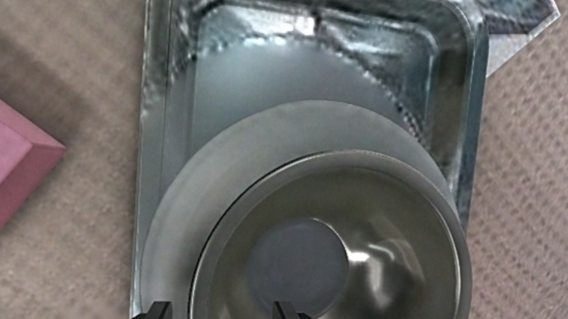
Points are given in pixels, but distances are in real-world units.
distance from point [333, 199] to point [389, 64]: 8.8cm
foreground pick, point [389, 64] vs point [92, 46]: Point [92, 46]
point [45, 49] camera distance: 17.3cm
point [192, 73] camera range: 19.4cm
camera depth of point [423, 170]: 21.9cm
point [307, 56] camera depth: 21.7cm
